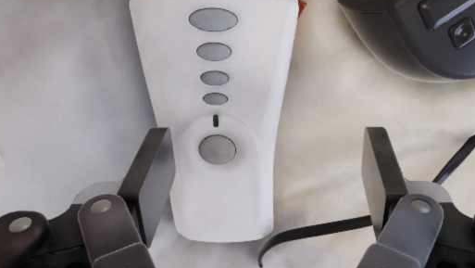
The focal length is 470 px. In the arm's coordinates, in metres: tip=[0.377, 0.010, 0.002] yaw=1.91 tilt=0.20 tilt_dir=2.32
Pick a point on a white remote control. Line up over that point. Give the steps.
White remote control: pixel (240, 31)
Going straight down, the gripper lands at: (265, 125)
Gap right in the picture: about -0.008 m
Gap up in the picture: about 0.039 m
Picture right, in the arm's axes = (cos(yaw), sin(yaw)) = (cos(1.91), sin(1.91)) = (-0.333, 0.943)
Picture up, in the arm's axes = (-sin(yaw), cos(yaw)) = (-0.943, -0.333)
Move = gap right * picture right + gap up * picture up = -0.008 * (-0.333, 0.943) + 0.039 * (-0.943, -0.333) = (-0.034, -0.021) m
Goal = tip + move = (0.377, 0.010) + (-0.034, -0.021) = (0.343, -0.011) m
Length of the move = sqrt((-0.034)^2 + (-0.021)^2) = 0.040 m
Lined up to begin with (within 0.02 m)? 0.040 >= 0.02, so no
